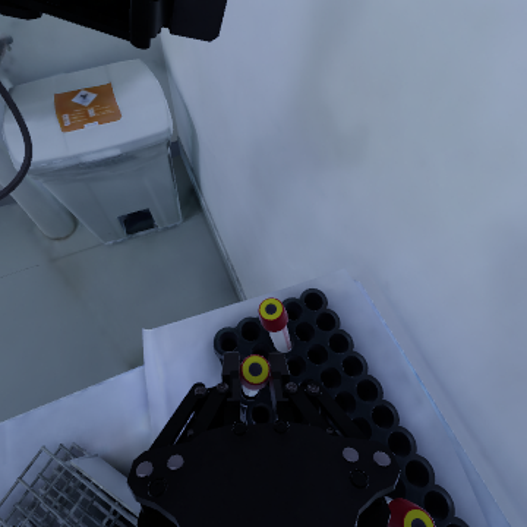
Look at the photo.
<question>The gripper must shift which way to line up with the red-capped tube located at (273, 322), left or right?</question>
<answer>right</answer>
